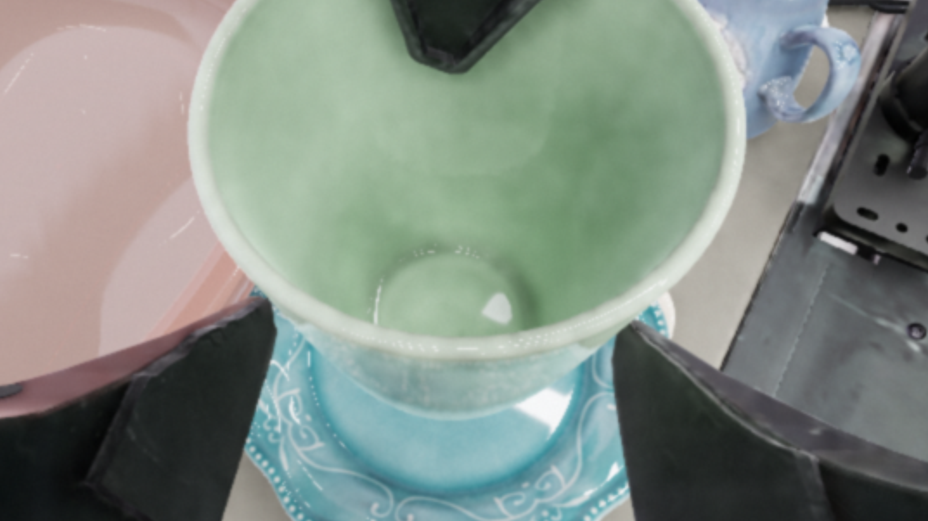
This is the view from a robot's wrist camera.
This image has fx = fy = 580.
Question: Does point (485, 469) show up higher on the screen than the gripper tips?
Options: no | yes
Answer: no

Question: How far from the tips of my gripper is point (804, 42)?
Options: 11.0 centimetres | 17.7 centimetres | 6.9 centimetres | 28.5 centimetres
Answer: 28.5 centimetres

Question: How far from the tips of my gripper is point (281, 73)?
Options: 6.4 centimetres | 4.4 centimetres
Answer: 6.4 centimetres

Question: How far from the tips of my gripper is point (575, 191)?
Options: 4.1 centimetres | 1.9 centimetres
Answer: 4.1 centimetres

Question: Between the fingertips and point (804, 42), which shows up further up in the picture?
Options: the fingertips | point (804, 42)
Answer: point (804, 42)

